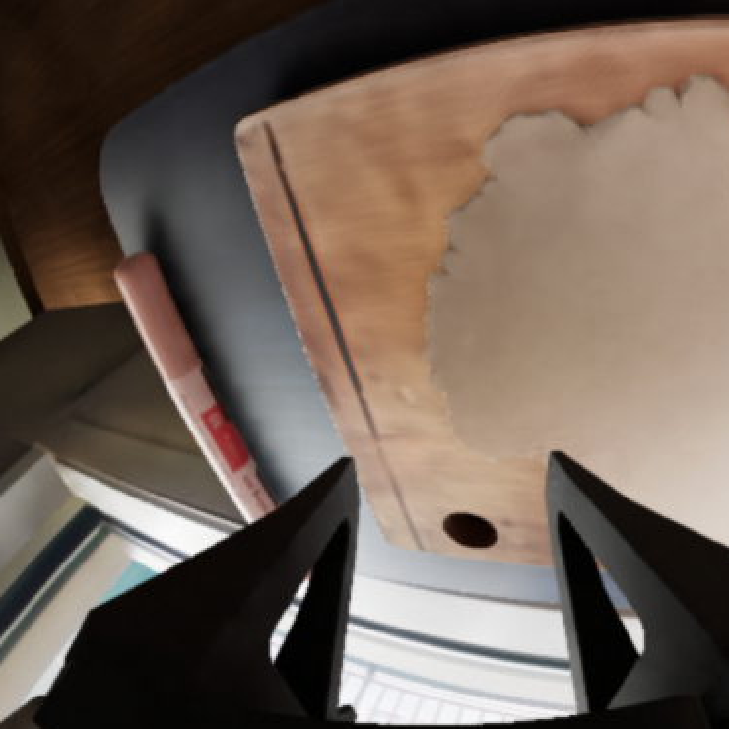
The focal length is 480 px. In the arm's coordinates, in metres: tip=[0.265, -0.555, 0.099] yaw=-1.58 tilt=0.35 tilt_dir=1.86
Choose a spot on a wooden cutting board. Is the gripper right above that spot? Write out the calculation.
Wooden cutting board: pixel (357, 251)
Going straight down, the gripper lands at: (517, 320)
Error right in the image ≈ -0.066 m
Error up in the image ≈ 0.021 m
Image right, in the arm's axes = (cos(yaw), sin(yaw)) = (cos(-1.58), sin(-1.58)) = (-0.009, -1.000)
Image up, in the arm's axes = (-sin(yaw), cos(yaw)) = (1.000, -0.009)
Move = error right × image right + error up × image up = -0.066 × (-0.009, -1.000) + 0.021 × (1.000, -0.009) = (0.022, 0.066) m
Target = tip + move = (0.265, -0.555) + (0.022, 0.066) = (0.287, -0.489) m
Length of the move = √(0.022² + 0.066²) = 0.070 m
Lined up (within 0.02 m)? 0.070 ≥ 0.02, so no
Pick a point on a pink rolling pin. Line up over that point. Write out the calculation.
Pink rolling pin: pixel (144, 288)
Going straight down, the gripper lands at: (517, 320)
Error right in the image ≈ -0.217 m
Error up in the image ≈ -0.008 m, ignoring height (the point only appears above the landing spot because of the viewpoint)
Image right, in the arm's axes = (cos(yaw), sin(yaw)) = (cos(-1.58), sin(-1.58)) = (-0.009, -1.000)
Image up, in the arm's axes = (-sin(yaw), cos(yaw)) = (1.000, -0.009)
Move = error right × image right + error up × image up = -0.217 × (-0.009, -1.000) + (-0.008) × (1.000, -0.009) = (-0.006, 0.217) m
Target = tip + move = (0.265, -0.555) + (-0.006, 0.217) = (0.259, -0.338) m
Length of the move = √((-0.006)² + 0.217²) = 0.217 m
Lined up before moving (within 0.02 m)? 0.217 ≥ 0.02, so no
